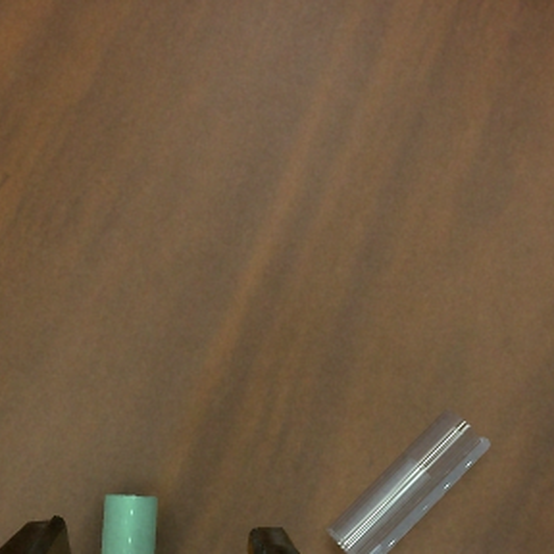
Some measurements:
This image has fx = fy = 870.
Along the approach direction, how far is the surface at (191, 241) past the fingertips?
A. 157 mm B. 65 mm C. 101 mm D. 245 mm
C

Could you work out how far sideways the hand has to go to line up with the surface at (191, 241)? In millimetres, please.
Right 7 mm

